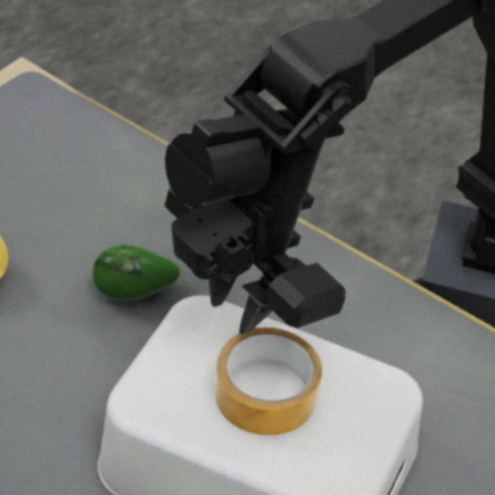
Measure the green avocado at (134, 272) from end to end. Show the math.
True span ≈ 9.1 cm
Endpoints: (92, 272), (179, 272)
Span in the image = 179 - 92 = 87 px
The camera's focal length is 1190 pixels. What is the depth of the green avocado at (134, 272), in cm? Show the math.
Depth = focal length * true span / span in the image = 1190 * 9.1 / 87 = 124.5 cm
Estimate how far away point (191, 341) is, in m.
1.126
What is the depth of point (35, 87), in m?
1.498
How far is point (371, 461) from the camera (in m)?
1.057
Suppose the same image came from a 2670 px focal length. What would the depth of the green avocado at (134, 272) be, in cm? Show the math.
Depth = focal length * true span / span in the image = 2670 * 9.1 / 87 = 279.3 cm
